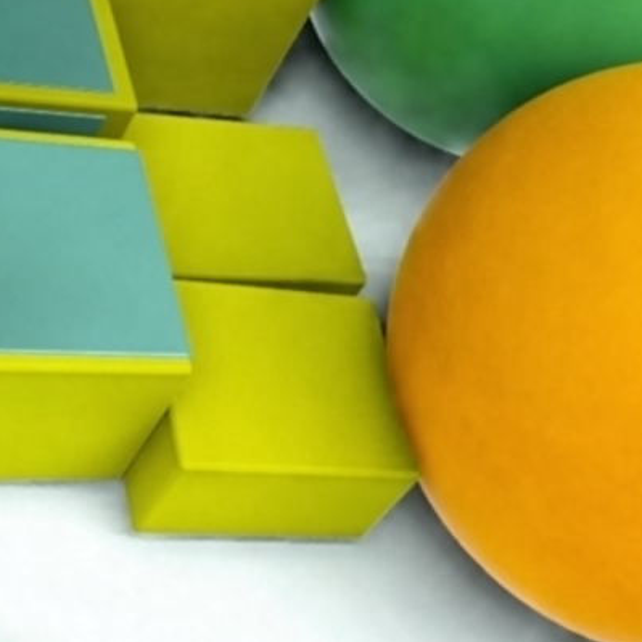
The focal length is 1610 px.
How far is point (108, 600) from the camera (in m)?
0.190
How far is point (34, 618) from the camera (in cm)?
18.5
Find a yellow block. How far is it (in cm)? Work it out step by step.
Position in the image: (259, 448)
Edge pixels: (270, 535), (276, 289)
Apparent size = sqrt((276 - 270)^2 + (535 - 289)^2) = 246 px
Actual size ≈ 3.1 cm
Distance from the camera = focal length * actual size / apparent size = 1610 * 3.1 / 246 = 20.3 cm
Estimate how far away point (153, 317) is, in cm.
18.1
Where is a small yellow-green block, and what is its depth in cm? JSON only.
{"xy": [200, 32], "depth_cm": 22.5}
